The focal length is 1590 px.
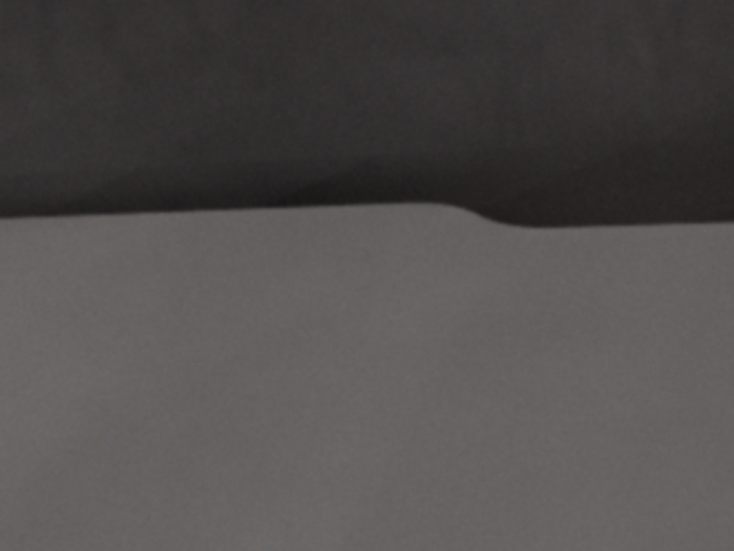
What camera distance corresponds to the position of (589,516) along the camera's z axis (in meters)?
0.461

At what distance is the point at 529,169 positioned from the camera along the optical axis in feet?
2.100

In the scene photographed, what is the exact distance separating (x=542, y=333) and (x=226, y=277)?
0.151 m

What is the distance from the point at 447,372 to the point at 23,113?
275 mm

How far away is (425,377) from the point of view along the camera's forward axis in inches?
21.51

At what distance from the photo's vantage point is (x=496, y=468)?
19.38 inches

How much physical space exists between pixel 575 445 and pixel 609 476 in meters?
0.020

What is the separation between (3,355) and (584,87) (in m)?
0.251

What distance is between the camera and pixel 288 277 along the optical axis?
0.633m

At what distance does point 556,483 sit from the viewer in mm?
478

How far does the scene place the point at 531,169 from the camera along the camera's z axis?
640 mm

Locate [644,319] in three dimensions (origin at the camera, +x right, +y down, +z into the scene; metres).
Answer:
(0.095, 0.015, 0.544)

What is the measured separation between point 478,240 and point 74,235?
7.78 inches

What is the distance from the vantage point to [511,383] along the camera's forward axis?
530 mm

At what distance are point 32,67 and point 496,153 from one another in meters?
0.214

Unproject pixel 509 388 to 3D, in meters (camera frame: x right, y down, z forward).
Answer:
(0.047, 0.037, 0.528)

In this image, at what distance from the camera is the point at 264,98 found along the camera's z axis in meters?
0.672

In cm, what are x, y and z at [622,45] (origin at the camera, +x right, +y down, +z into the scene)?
(9.7, -8.7, 60.2)
